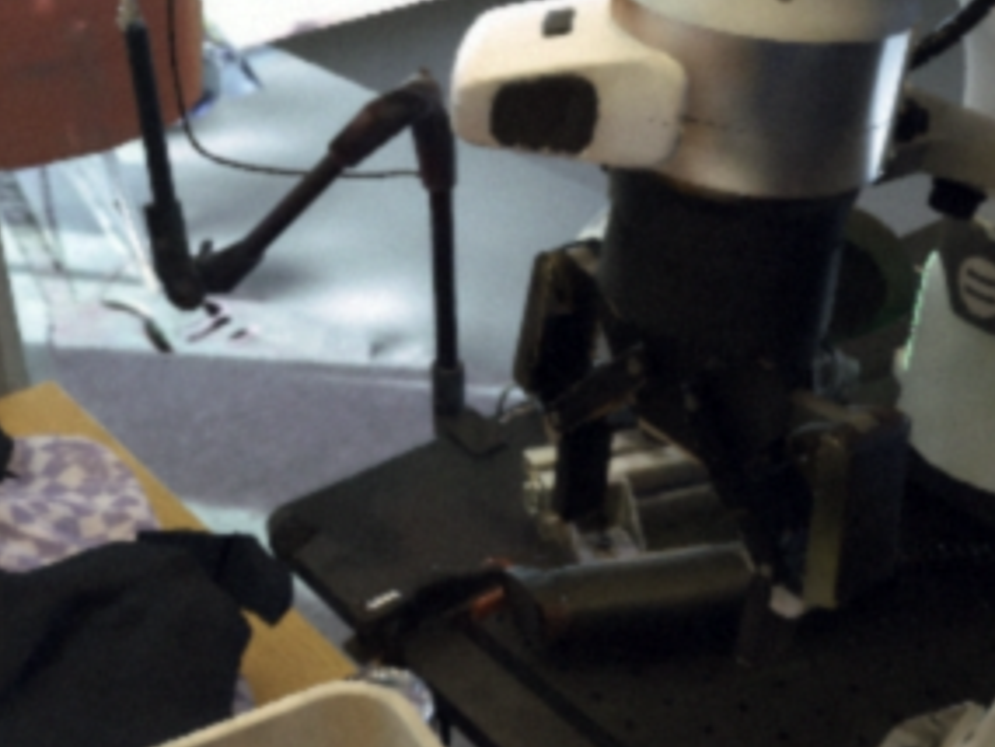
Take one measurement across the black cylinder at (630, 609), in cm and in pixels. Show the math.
True size ≈ 4.6 cm
Edge pixels: (624, 555), (634, 645)
Size in pixels = sqrt((634 - 624)^2 + (645 - 555)^2) = 91 px
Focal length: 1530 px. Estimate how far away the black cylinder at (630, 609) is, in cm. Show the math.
Depth = focal length * true size / size in pixels = 1530 * 4.6 / 91 = 77.3 cm
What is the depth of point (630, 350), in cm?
50.2
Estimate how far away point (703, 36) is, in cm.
41.0
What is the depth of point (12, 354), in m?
1.087
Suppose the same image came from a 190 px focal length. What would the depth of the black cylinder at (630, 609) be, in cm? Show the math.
Depth = focal length * true size / size in pixels = 190 * 4.6 / 91 = 9.6 cm
